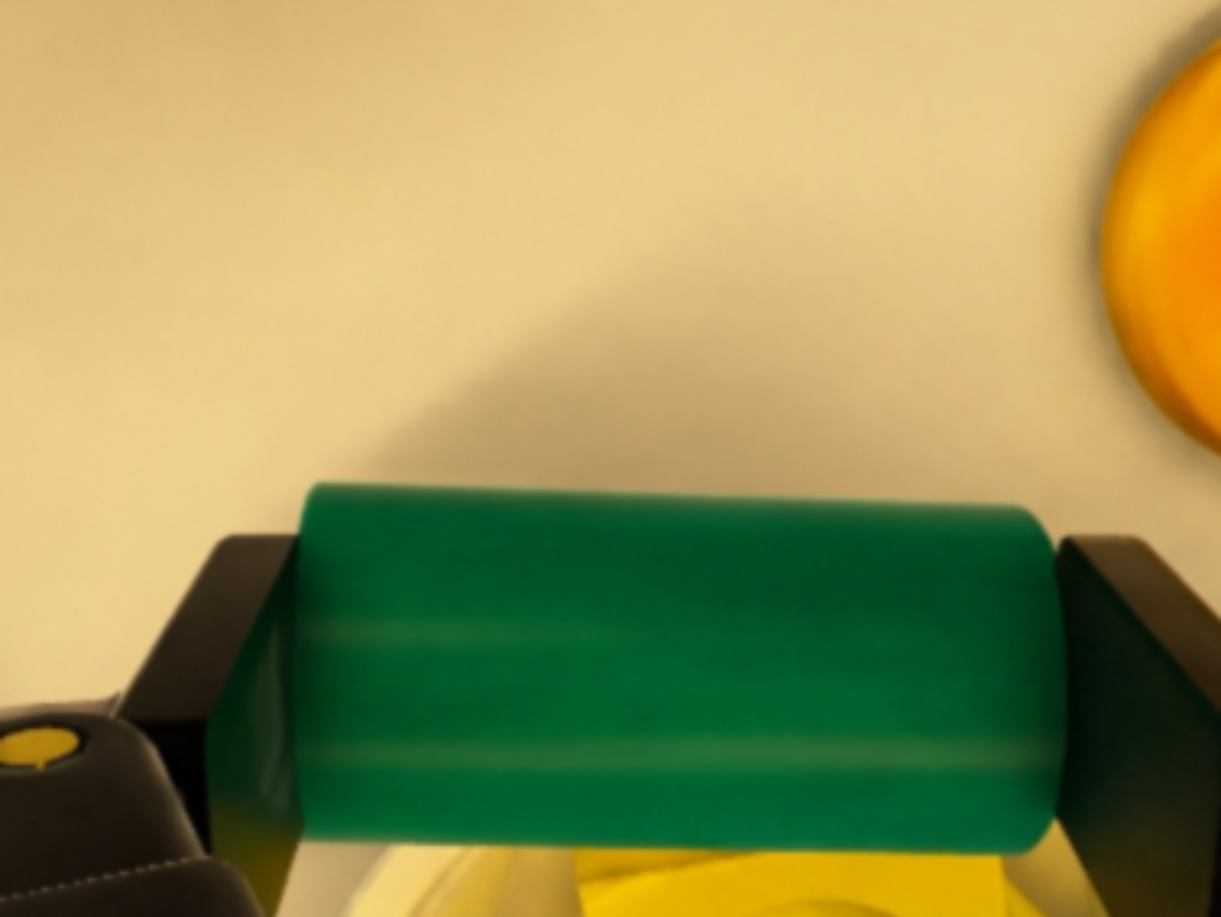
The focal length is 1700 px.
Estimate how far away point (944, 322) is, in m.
0.260
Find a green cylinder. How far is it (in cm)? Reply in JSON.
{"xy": [403, 695], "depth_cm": 12.6}
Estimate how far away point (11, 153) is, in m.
0.250
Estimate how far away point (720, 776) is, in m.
0.129
